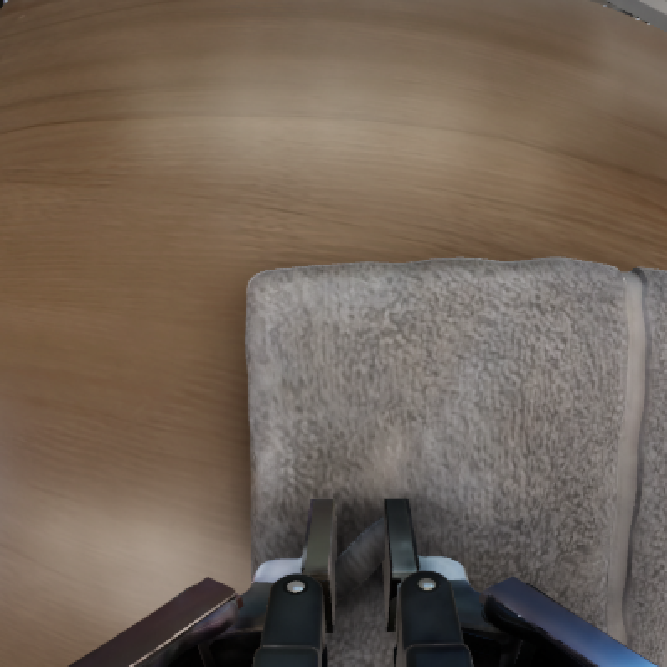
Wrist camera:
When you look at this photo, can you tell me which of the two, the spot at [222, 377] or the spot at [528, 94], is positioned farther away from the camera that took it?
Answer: the spot at [528, 94]
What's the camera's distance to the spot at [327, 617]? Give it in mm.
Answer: 103 millimetres
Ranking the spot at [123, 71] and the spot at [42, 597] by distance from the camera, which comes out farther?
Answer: the spot at [123, 71]
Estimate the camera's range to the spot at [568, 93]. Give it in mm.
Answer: 206 millimetres
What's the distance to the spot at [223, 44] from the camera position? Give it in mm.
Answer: 221 millimetres
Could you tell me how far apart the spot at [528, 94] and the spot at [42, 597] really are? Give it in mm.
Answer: 318 millimetres
